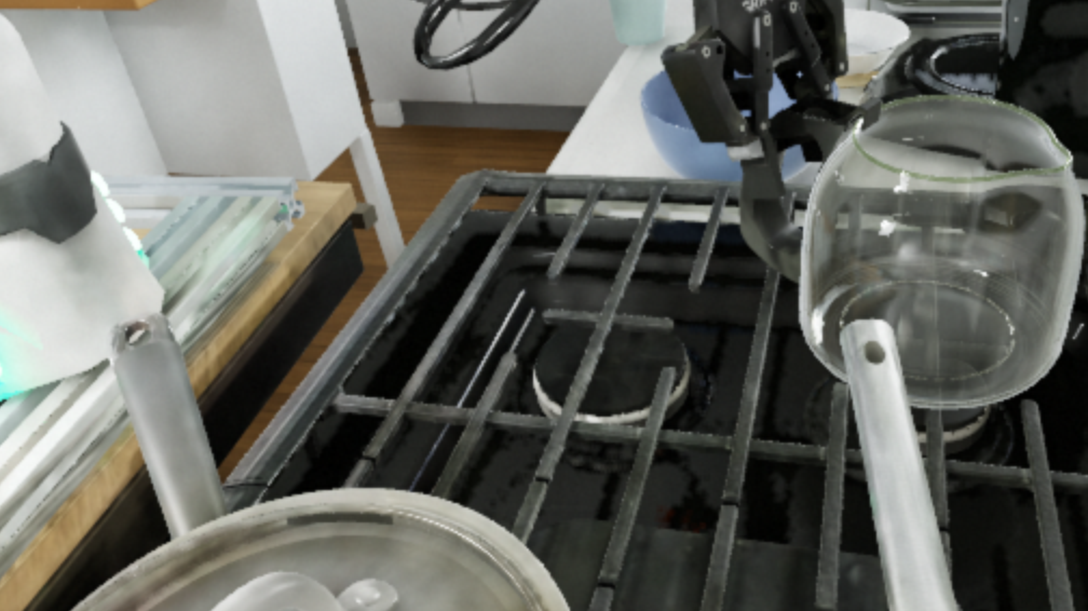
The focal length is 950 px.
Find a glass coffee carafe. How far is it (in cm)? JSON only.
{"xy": [886, 214], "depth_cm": 47.7}
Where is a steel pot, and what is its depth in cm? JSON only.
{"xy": [167, 413], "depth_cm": 41.5}
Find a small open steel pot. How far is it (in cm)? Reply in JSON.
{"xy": [925, 575], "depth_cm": 33.8}
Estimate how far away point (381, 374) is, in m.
0.657
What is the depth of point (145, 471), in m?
0.675
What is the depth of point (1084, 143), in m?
0.773
